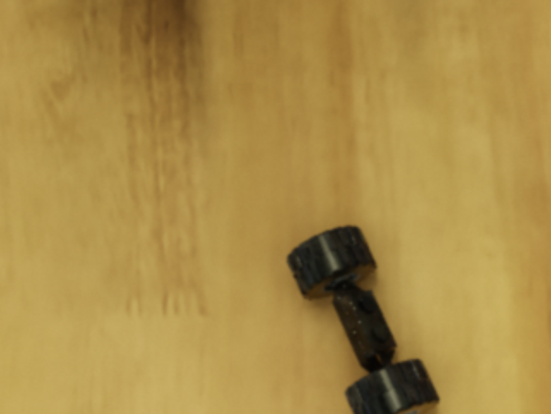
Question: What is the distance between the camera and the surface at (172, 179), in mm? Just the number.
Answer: 346

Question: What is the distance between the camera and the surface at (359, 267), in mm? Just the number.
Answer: 316

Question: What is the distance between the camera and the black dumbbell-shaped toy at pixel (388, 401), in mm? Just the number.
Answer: 302

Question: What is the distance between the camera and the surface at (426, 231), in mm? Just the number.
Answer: 337

